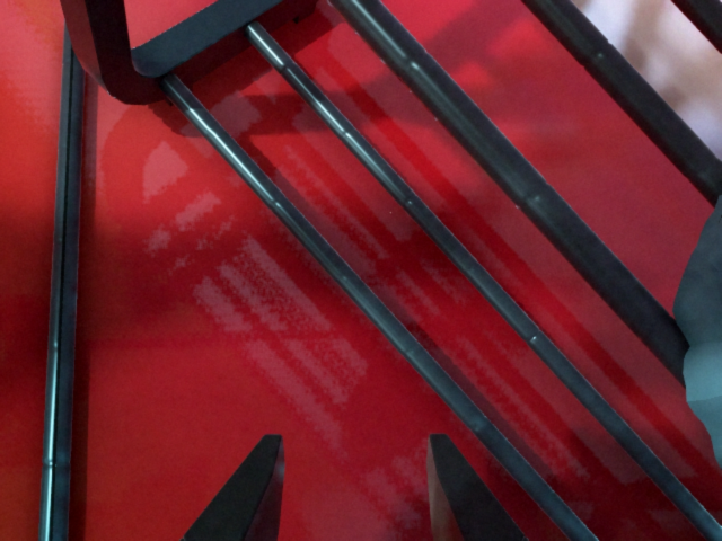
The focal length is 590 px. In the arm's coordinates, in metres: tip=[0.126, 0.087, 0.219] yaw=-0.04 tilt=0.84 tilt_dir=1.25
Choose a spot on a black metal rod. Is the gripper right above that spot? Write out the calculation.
Black metal rod: pixel (55, 435)
Going straight down, the gripper lands at: (260, 458)
Offset right in the image ≈ -0.089 m
Offset up in the image ≈ 0.008 m
Image right, in the arm's axes = (cos(yaw), sin(yaw)) = (cos(-0.04), sin(-0.04)) = (0.999, -0.040)
Image up, in the arm's axes = (-sin(yaw), cos(yaw)) = (0.040, 0.999)
Move = offset right × image right + offset up × image up = -0.089 × (0.999, -0.040) + 0.008 × (0.040, 0.999) = (-0.089, 0.012) m
Goal = tip + move = (0.126, 0.087) + (-0.089, 0.012) = (0.037, 0.099) m
Distance to move = √((-0.089)² + 0.012²) = 0.090 m
Lined up (within 0.02 m)? 0.090 ≥ 0.02, so no
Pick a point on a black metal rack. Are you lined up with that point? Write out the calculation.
Black metal rack: pixel (210, 30)
Going straight down, the gripper lands at: (260, 458)
Offset right in the image ≈ -0.042 m
Offset up in the image ≈ 0.215 m
Image right, in the arm's axes = (cos(yaw), sin(yaw)) = (cos(-0.04), sin(-0.04)) = (0.999, -0.040)
Image up, in the arm's axes = (-sin(yaw), cos(yaw)) = (0.040, 0.999)
Move = offset right × image right + offset up × image up = -0.042 × (0.999, -0.040) + 0.215 × (0.040, 0.999) = (-0.033, 0.216) m
Goal = tip + move = (0.126, 0.087) + (-0.033, 0.216) = (0.093, 0.303) m
Distance to move = √((-0.033)² + 0.216²) = 0.219 m
Lined up (within 0.02 m)? 0.219 ≥ 0.02, so no
